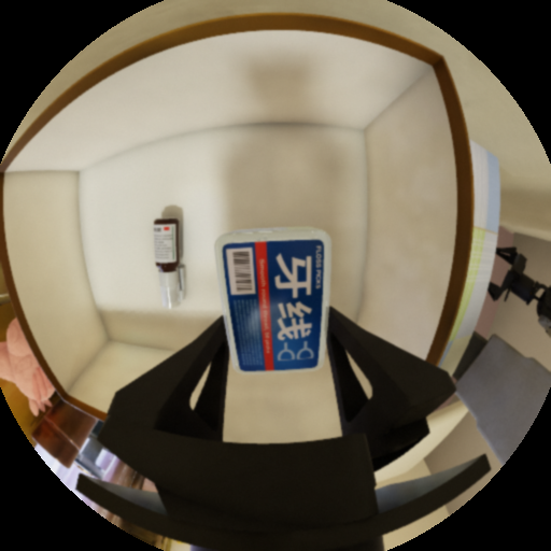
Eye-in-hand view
[INFO] the brown spray bottle at (170, 277) sideways distance from gripper: 3.8 in left
